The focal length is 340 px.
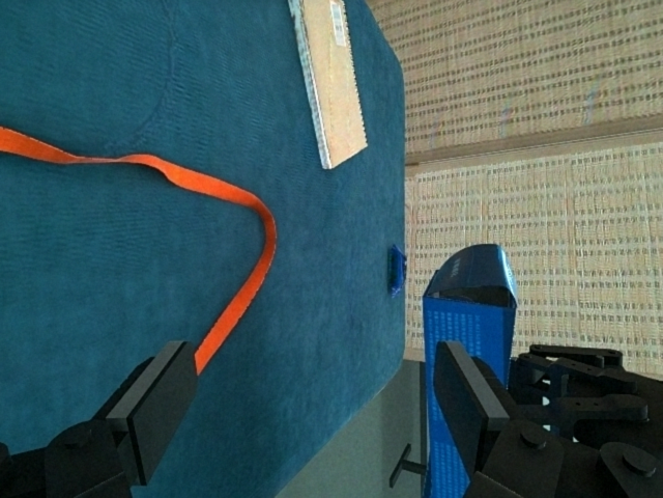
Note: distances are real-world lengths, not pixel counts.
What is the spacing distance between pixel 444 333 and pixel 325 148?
0.304 metres

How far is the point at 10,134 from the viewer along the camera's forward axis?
0.526ft

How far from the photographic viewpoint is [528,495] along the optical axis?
6.4cm

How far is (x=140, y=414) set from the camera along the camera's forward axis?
0.087 m

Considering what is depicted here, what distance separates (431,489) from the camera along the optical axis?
25.8cm

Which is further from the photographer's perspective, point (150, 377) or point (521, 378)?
point (521, 378)

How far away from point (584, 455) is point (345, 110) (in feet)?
1.624

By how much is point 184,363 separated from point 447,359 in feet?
0.280

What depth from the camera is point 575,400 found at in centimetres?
19.8

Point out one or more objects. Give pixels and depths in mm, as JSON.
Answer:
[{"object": "orange lanyard", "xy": [8, 144], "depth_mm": 164}, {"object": "brown spiral notebook", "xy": [346, 139], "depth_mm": 505}, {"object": "blue snack packet", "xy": [394, 280], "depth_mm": 698}]

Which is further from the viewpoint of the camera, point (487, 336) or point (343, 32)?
point (343, 32)

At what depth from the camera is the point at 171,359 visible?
106mm

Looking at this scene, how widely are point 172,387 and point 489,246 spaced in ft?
0.698

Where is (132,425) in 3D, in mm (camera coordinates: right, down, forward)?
(-49, 43, 84)

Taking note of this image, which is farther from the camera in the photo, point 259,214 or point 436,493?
point 259,214

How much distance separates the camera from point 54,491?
6.5 centimetres

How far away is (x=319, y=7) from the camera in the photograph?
1.414ft

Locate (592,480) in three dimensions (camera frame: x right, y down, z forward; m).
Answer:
(0.055, 0.049, 0.072)
